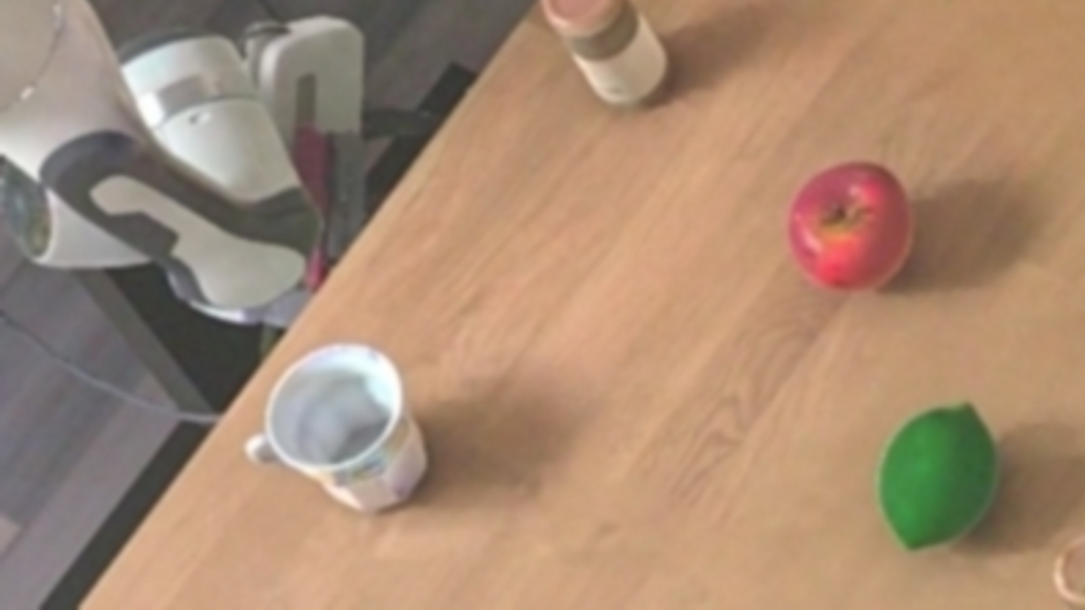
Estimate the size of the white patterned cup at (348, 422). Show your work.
True size ≈ 10.0 cm
Edges: (277, 387), (425, 461)
Apparent size = √((425 - 277)² + (461 - 387)²) = 165 px
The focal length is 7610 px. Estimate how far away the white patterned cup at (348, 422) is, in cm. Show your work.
Depth = focal length × true size / apparent size = 7610 × 10.0 / 165 = 461.2 cm
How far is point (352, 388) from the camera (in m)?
4.528
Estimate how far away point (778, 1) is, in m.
4.661
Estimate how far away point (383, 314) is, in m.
4.606
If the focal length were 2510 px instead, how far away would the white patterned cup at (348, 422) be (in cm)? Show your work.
Depth = focal length × true size / apparent size = 2510 × 10.0 / 165 = 152.1 cm
